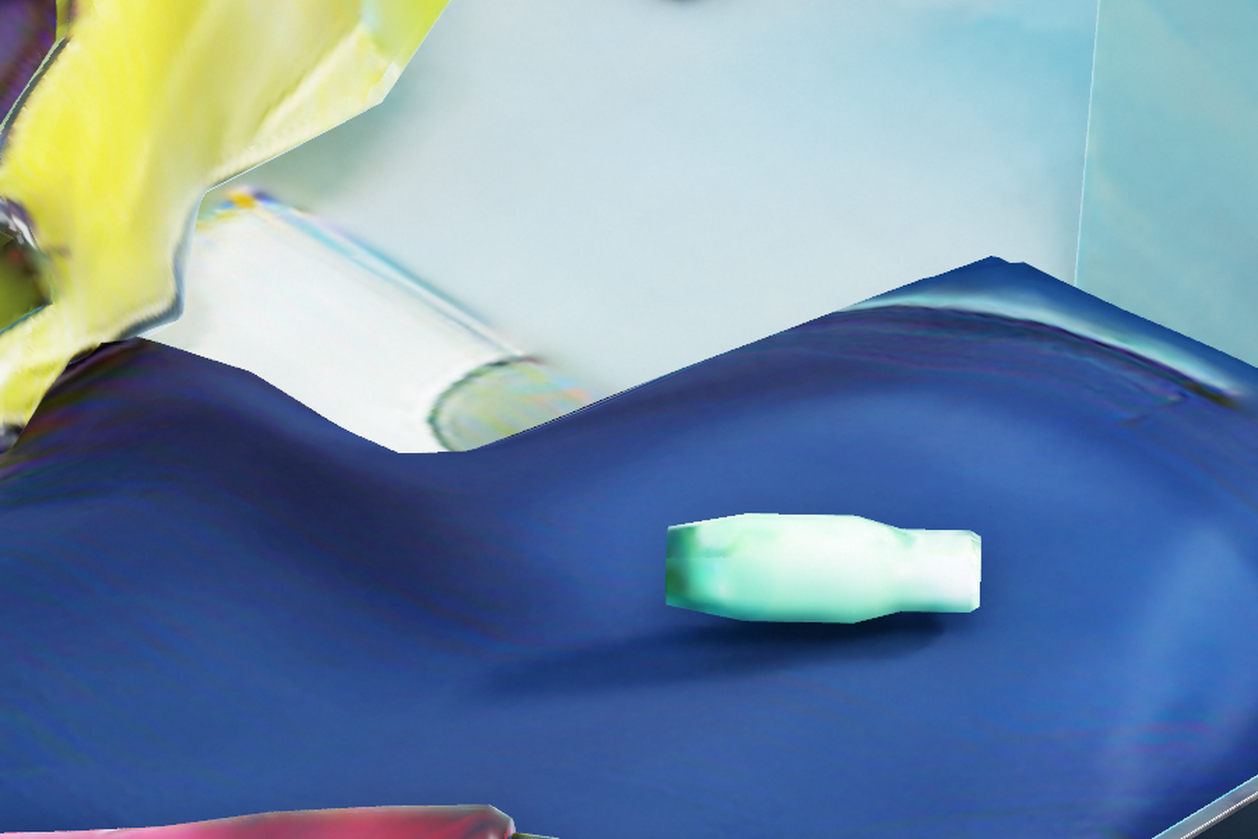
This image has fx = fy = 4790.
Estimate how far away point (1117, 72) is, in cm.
58.4
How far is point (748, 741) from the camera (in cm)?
47.2
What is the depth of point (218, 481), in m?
0.510
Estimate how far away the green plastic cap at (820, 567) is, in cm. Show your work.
Real span ≈ 3.1 cm
Endpoints: (665, 565), (979, 571)
Span in the image = √((979 - 665)² + (571 - 565)²) = 314 px
Depth = focal length · real span / span in the image = 4790 · 3.1 / 314 = 47.3 cm
